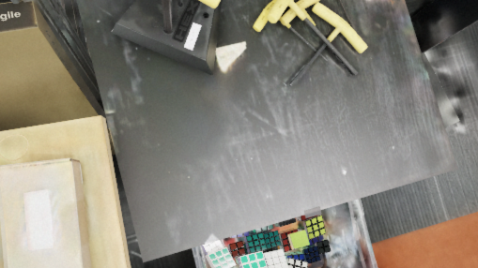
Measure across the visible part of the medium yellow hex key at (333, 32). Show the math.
True size: about 4.0 cm
Opposite edges: (327, 39), (345, 21)
Apparent size = sqrt((345 - 327)^2 + (39 - 21)^2) = 25 px
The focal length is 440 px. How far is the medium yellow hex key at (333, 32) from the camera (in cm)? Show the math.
Distance = focal length * true size / apparent size = 440 * 4.0 / 25 = 70.4 cm
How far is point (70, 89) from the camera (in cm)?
90.3
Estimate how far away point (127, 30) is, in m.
0.604
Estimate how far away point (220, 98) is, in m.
0.652
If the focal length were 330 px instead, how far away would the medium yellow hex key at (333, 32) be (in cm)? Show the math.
Distance = focal length * true size / apparent size = 330 * 4.0 / 25 = 52.8 cm
